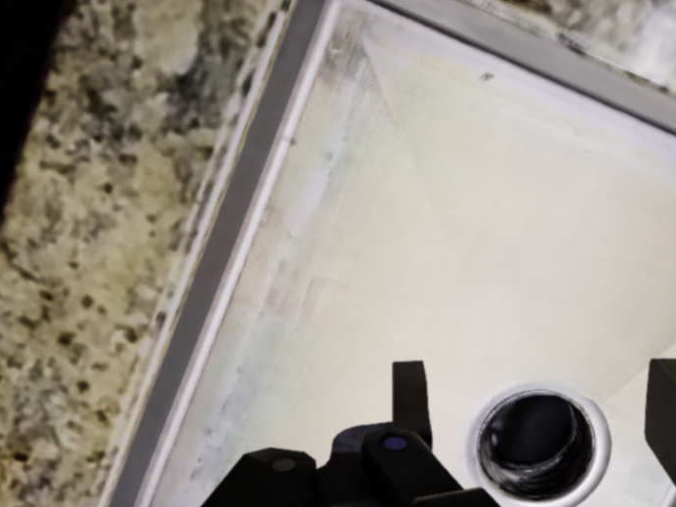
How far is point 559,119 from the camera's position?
46.9 cm

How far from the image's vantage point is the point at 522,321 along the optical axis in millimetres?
511

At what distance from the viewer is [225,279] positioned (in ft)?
1.663

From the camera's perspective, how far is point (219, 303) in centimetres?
51.3

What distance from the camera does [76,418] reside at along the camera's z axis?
0.371 metres

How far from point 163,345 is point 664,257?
354 mm

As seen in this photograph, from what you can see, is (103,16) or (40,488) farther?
(40,488)

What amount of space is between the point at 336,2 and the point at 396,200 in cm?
14.0

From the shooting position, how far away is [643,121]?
46.1cm

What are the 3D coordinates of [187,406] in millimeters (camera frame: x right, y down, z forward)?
(-112, 115, 535)

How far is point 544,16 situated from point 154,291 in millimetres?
228

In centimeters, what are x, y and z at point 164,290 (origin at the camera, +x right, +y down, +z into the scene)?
(-8.5, 1.8, 35.1)

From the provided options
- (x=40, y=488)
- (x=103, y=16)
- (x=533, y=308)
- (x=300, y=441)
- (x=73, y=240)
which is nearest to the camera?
(x=103, y=16)

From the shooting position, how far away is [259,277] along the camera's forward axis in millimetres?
508

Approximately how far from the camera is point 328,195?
492 millimetres

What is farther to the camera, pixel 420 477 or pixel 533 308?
pixel 533 308

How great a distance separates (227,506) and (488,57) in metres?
0.411

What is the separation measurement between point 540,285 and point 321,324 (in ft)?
0.539

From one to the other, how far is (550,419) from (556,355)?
0.310 ft

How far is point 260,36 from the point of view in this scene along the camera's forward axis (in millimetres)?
319

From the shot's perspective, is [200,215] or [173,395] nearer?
[200,215]

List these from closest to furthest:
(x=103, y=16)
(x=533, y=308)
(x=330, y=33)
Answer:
(x=103, y=16) < (x=330, y=33) < (x=533, y=308)

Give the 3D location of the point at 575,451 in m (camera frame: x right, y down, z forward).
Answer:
(0.195, 0.162, 0.560)
